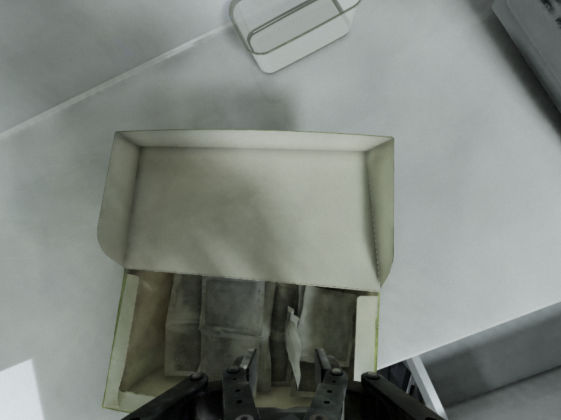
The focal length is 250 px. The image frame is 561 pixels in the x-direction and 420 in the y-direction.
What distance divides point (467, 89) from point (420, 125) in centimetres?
8.3

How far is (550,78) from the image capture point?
0.308 meters

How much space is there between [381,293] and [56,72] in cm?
58.8

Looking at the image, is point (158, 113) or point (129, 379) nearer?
point (129, 379)

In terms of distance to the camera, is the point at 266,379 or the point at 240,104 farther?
the point at 240,104

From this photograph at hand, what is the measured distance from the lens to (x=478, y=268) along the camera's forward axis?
306 mm

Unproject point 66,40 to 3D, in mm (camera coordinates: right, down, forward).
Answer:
(-300, -236, 379)

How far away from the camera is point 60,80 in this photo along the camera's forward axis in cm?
42.5

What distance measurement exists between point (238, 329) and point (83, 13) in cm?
45.7

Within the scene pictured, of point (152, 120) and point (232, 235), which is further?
point (152, 120)

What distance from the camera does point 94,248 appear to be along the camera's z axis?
0.402 m

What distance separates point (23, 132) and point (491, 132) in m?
0.757

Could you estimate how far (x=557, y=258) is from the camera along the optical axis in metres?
0.293

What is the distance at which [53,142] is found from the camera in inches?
17.85

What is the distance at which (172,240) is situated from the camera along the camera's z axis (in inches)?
9.85

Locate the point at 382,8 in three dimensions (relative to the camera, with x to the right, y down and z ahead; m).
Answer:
(0.161, -0.311, 0.400)

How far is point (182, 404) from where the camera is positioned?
0.109 m

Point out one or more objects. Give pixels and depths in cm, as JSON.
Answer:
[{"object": "tea bag", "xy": [294, 351], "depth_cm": 21.9}, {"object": "clear food box", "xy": [302, 23], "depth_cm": 41.6}]
